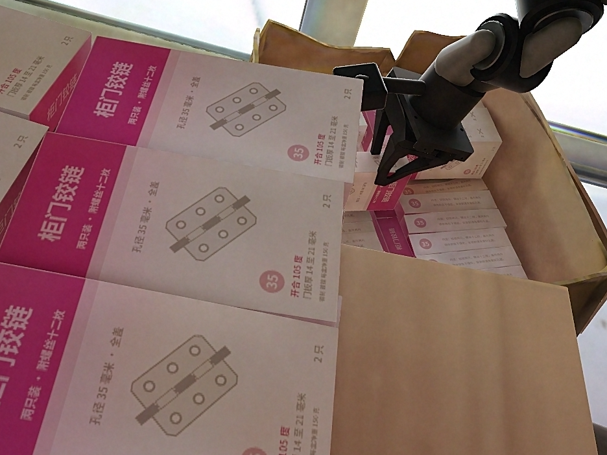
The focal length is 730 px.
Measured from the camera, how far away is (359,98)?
1.094 feet

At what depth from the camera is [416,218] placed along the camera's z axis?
839 millimetres

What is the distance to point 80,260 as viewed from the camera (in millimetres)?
260

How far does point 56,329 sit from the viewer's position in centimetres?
23.7

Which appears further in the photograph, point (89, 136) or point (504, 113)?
point (504, 113)

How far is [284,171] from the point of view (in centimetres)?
30.1

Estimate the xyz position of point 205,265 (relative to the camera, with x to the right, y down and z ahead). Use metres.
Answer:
(-0.036, 0.014, 0.268)

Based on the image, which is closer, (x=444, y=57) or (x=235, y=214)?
(x=235, y=214)

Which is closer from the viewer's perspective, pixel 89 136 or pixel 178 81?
pixel 89 136

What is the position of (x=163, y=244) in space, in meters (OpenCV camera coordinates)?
(-0.052, 0.006, 0.270)

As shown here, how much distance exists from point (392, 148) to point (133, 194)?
0.450m

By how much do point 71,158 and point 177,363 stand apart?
0.098 meters

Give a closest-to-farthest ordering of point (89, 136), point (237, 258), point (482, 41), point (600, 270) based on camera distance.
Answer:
point (237, 258)
point (89, 136)
point (482, 41)
point (600, 270)

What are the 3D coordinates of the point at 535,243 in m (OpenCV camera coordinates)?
(0.258, 0.018, 0.815)

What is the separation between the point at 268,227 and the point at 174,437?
0.293 ft

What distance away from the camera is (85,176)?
0.923 ft

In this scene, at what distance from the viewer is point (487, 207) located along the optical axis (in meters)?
0.872

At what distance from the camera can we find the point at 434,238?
82.5 cm

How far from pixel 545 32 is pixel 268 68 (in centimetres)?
32.7

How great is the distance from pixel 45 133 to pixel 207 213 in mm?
75

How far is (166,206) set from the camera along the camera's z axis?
0.918 feet

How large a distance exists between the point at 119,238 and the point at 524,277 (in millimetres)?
632

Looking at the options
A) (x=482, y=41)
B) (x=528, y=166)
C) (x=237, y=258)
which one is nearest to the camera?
(x=237, y=258)
